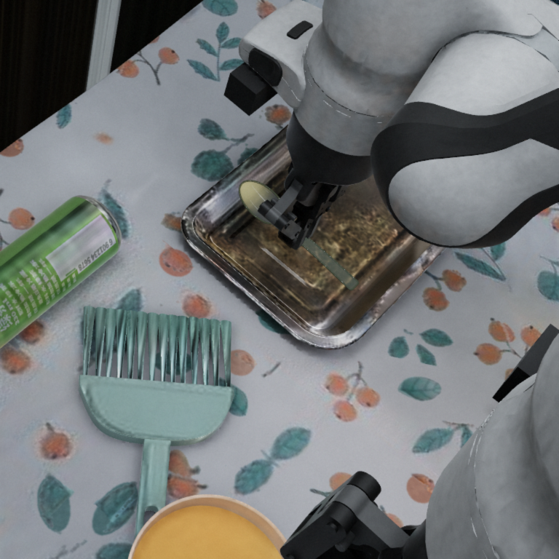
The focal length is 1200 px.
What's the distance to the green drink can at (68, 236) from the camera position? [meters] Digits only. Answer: 0.913
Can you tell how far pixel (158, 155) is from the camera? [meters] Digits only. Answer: 1.045
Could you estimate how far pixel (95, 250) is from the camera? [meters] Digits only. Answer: 0.927
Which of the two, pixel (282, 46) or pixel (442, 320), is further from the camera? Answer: pixel (442, 320)
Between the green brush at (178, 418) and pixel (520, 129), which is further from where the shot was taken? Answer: green brush at (178, 418)
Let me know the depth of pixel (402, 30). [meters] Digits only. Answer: 0.730
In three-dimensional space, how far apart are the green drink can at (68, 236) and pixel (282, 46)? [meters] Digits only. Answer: 0.223
